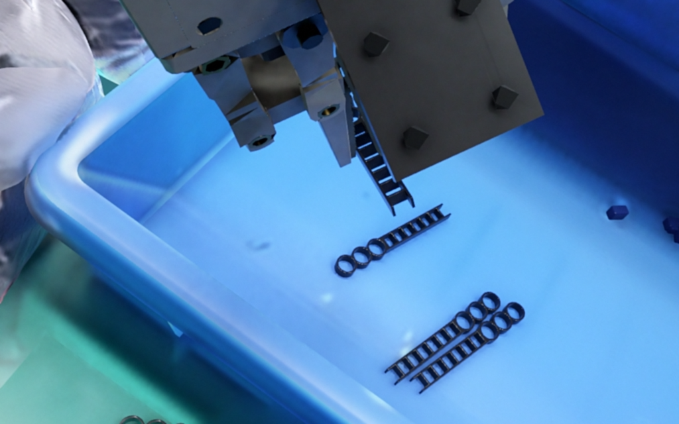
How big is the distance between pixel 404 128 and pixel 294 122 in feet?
0.877

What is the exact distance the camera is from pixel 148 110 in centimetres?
28.5

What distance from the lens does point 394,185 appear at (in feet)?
0.766

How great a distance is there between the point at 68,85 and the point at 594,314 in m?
0.260

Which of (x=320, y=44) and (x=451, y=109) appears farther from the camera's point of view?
(x=320, y=44)

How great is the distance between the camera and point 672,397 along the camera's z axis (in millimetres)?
350

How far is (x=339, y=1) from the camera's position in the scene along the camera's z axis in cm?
11.7

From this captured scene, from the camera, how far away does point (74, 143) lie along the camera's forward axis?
26.3 cm

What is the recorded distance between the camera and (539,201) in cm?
39.6

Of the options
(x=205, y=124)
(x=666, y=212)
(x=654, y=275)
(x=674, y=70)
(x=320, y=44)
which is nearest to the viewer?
(x=320, y=44)

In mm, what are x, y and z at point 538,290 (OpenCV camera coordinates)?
(97, 38, 364)

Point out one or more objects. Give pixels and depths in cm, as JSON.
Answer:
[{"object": "black plastic strip", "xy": [502, 315], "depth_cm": 34.7}]

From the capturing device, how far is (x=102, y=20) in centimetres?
31.1

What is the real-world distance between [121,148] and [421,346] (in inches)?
5.96

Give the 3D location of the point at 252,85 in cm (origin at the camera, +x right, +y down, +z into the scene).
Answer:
(-2.1, -3.1, 18.0)

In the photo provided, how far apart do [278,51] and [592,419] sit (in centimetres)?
25.2

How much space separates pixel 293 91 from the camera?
17.9 cm

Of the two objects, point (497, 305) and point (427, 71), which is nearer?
point (427, 71)
